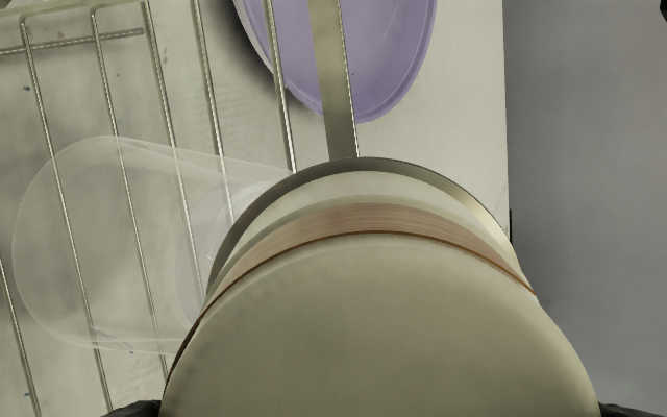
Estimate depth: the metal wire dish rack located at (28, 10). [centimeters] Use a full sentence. In this image, the depth of the metal wire dish rack located at (28, 10) is roughly 22.3 centimeters.
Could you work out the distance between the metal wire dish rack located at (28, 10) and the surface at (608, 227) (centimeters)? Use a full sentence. The distance of the metal wire dish rack located at (28, 10) from the surface at (608, 227) is about 57.9 centimeters.
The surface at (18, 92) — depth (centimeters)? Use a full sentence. The camera is separated from the surface at (18, 92) by 29.2 centimeters.
